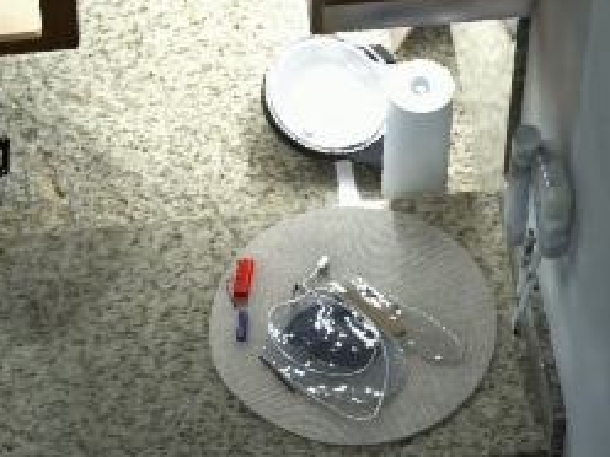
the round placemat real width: 0.4m
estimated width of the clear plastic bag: 0.2m
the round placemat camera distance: 4.4m
